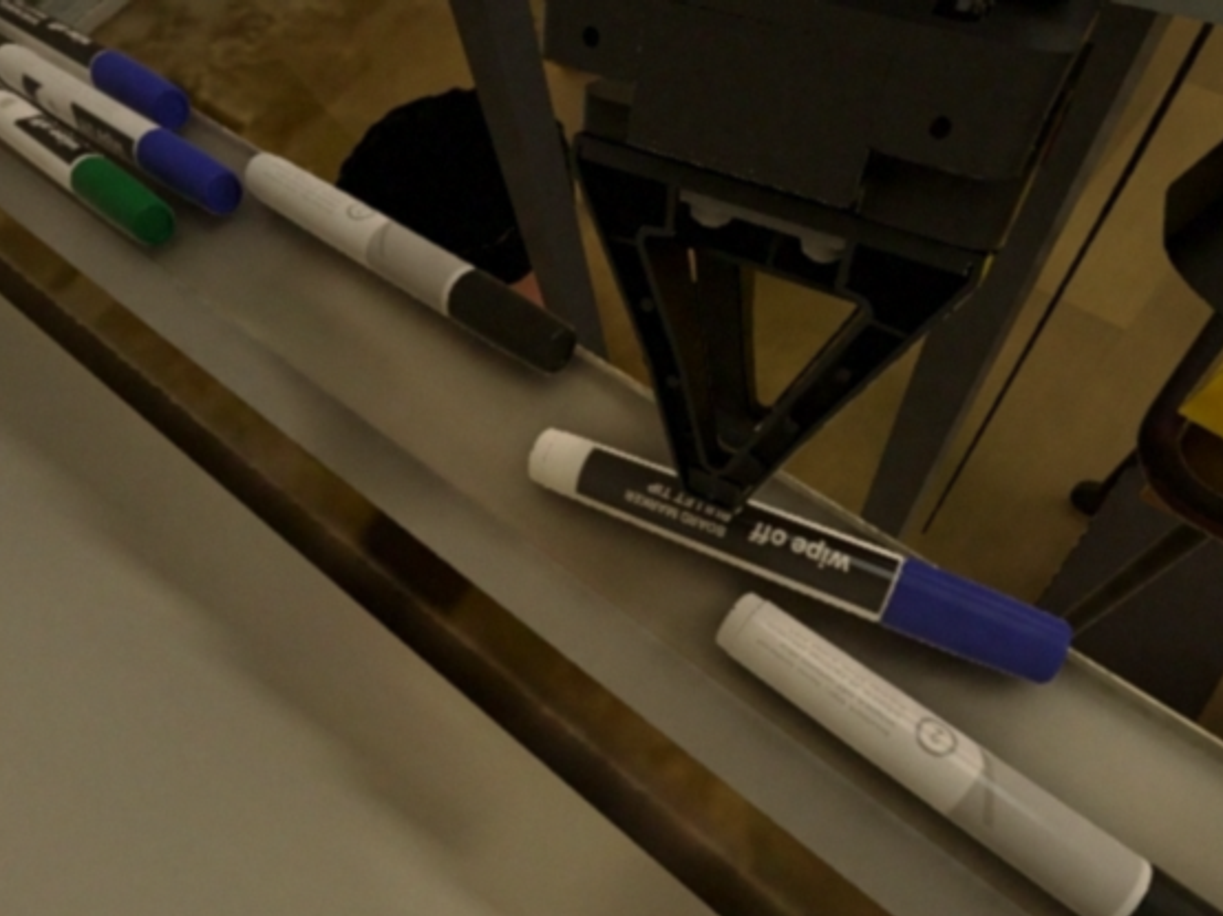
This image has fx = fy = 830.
**is the black marker at (775, 641) over 3.6 centimetres wide
Answer yes or no.**
no

**how far away is the black marker at (775, 641) from the camera in this shot
Roughly is fine. Spell it out.**
twenty centimetres

